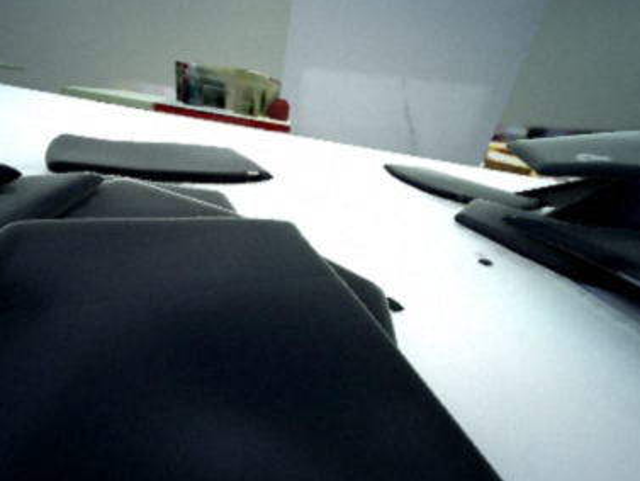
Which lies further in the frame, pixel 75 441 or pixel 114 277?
pixel 114 277

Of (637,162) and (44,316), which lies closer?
(44,316)

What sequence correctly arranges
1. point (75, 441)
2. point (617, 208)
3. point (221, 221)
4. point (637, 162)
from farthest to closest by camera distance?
point (617, 208), point (637, 162), point (221, 221), point (75, 441)

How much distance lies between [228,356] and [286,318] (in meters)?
0.024

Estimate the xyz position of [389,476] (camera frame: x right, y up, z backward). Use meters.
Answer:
(0.016, -0.057, -0.069)

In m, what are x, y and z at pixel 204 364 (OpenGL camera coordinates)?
(-0.033, -0.035, -0.074)

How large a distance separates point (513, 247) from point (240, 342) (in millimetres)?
287

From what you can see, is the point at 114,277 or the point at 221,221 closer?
the point at 114,277

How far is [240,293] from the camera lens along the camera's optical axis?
0.100 metres

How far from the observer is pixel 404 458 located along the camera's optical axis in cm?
7.4

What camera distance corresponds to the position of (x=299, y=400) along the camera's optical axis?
0.076 m

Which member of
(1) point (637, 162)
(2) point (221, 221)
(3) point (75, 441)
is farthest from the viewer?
(1) point (637, 162)

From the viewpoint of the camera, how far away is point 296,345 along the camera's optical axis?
0.090 metres

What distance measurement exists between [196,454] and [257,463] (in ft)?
0.045

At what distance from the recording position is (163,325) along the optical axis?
7.9 cm

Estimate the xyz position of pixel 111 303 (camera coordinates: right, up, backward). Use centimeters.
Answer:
(-6.6, -2.0, -7.9)

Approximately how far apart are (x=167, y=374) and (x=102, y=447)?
19 millimetres

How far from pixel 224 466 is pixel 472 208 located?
36.5cm

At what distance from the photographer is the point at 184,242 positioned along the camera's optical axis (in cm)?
11.4

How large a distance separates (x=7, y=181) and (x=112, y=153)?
17.6 cm

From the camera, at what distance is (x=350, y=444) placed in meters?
0.071

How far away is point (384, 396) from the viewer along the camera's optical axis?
8.6 centimetres

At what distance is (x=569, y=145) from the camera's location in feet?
1.020
